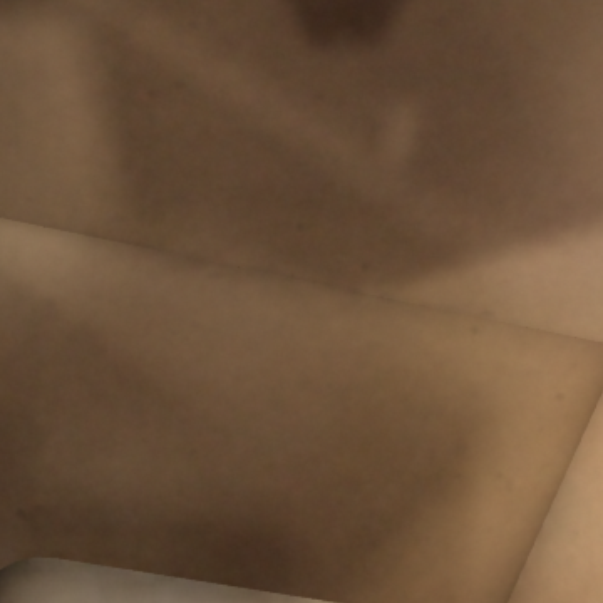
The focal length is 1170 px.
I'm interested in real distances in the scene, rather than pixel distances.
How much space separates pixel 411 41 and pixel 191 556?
8.5 centimetres

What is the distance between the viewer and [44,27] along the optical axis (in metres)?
0.131

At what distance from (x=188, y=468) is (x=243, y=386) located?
0.016m

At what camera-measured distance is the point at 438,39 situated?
0.446ft

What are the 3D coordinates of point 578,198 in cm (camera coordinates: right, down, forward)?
(3.6, -1.3, 15.3)

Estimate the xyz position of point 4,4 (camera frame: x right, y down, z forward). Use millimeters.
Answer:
(-32, -32, 129)

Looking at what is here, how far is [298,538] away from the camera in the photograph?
17.8 cm

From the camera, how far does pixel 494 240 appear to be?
0.513ft

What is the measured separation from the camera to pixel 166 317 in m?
0.159

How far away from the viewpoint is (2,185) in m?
0.146

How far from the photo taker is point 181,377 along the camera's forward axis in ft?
0.536

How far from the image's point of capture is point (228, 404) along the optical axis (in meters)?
0.166

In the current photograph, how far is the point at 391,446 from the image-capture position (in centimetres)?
17.3

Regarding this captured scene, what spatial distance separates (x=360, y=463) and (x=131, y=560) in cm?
3.8

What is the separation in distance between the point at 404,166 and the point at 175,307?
3.6 cm

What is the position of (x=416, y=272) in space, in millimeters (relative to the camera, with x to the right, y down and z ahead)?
(15, -4, 159)
